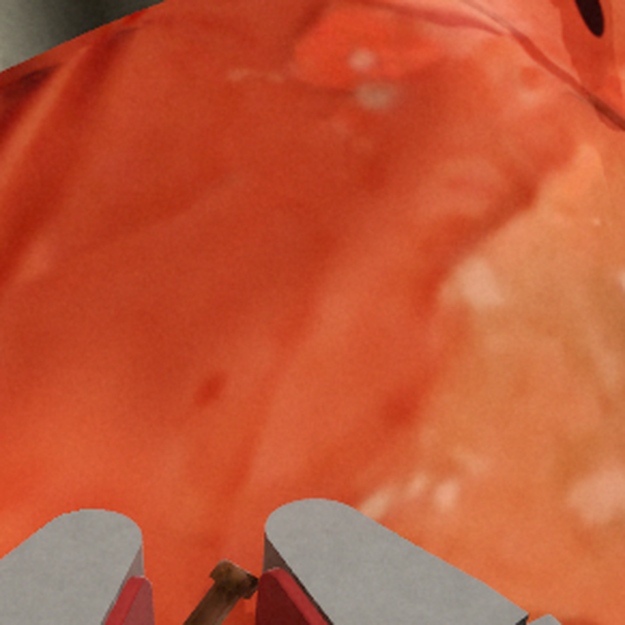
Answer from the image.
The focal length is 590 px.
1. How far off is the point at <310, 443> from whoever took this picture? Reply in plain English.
The camera is 14.7 centimetres from the point at <310, 443>.
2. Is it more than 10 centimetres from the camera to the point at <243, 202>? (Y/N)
Y
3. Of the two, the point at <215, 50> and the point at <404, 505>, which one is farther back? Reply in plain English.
The point at <215, 50> is the farther one.
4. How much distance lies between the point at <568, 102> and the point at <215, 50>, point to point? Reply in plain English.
That's roughly 14.3 centimetres.
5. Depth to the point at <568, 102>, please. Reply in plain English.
Around 21.7 centimetres.
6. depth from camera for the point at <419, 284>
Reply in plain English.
17.1 centimetres from the camera.
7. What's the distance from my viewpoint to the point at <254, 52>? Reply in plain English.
19.5 centimetres, roughly.
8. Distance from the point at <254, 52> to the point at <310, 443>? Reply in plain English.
My estimate is 13.5 centimetres.
